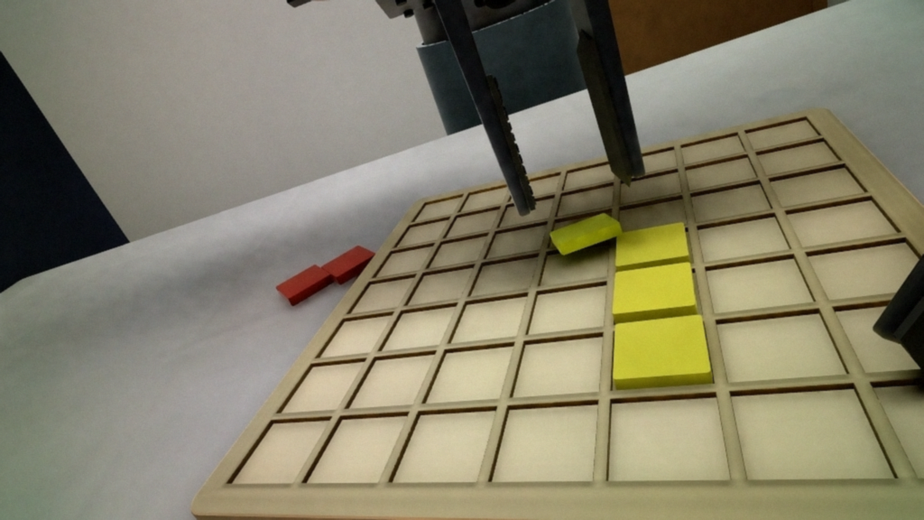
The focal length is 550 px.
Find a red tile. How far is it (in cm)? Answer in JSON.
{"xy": [361, 255], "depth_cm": 30.2}
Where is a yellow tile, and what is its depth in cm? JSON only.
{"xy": [587, 229], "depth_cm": 22.2}
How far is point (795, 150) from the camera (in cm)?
24.1
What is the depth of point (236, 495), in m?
0.17
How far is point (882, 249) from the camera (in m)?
0.17
